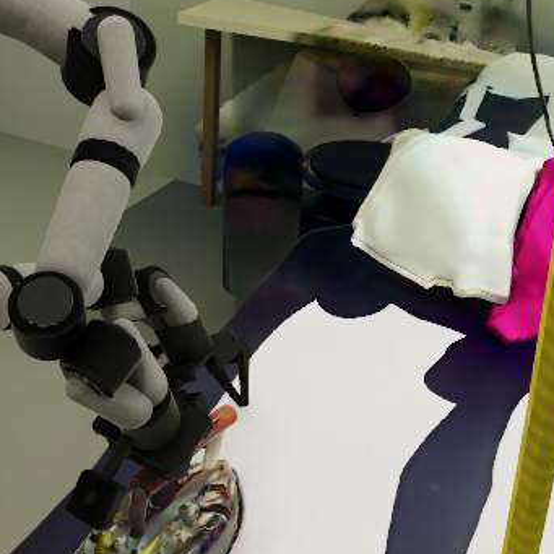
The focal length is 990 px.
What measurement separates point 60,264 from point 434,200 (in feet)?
2.59

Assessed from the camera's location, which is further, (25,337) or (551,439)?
(25,337)

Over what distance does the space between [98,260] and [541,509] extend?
676 mm

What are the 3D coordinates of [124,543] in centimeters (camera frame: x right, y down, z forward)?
(-15.2, 26.4, 100.7)

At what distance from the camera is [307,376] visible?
1345mm

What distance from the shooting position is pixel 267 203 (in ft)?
9.31

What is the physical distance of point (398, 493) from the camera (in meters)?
1.16

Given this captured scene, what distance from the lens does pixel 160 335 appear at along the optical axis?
1178mm

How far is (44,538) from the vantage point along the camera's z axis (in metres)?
1.07

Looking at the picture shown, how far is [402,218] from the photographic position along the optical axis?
5.027 ft

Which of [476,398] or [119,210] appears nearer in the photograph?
[119,210]

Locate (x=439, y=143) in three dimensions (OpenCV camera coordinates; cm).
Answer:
(26.4, -21.6, 160.4)

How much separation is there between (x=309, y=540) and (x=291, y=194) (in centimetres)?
185.4

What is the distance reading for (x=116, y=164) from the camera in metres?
0.92

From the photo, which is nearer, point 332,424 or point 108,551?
point 108,551

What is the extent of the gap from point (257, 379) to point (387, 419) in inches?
7.19

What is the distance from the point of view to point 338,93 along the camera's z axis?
305.6 cm

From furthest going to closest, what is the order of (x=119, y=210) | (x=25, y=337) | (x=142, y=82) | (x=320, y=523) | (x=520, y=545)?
(x=320, y=523), (x=142, y=82), (x=119, y=210), (x=25, y=337), (x=520, y=545)

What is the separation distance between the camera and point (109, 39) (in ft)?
3.09

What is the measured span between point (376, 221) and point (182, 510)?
0.67m

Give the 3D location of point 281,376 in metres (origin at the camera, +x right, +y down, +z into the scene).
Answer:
(0.007, 0.132, 1.342)

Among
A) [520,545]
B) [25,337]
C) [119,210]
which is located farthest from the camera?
[119,210]

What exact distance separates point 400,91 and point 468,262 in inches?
59.62
